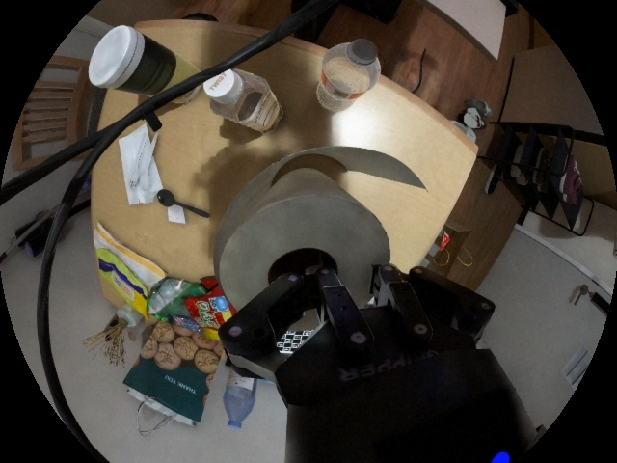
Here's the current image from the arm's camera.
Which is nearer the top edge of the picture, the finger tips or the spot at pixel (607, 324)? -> The finger tips are nearer the top of the picture than the spot at pixel (607, 324).
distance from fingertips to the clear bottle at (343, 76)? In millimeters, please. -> Estimated at 181 mm.
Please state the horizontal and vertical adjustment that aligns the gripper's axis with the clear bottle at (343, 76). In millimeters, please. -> Move the gripper 9 mm to the right and 167 mm up.
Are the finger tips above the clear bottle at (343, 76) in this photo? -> No.
